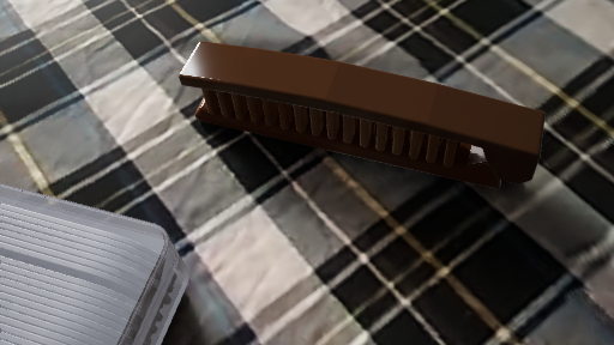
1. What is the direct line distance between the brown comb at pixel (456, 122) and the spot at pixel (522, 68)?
5.5cm.
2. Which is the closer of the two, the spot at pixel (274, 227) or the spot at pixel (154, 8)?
The spot at pixel (274, 227).
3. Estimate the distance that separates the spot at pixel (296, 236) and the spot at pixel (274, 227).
0.7cm.
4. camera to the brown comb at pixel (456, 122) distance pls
13.2cm.
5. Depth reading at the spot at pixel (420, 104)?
13.5cm.
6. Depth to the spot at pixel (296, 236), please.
14.4cm.
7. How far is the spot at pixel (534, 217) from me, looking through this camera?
14.4cm.
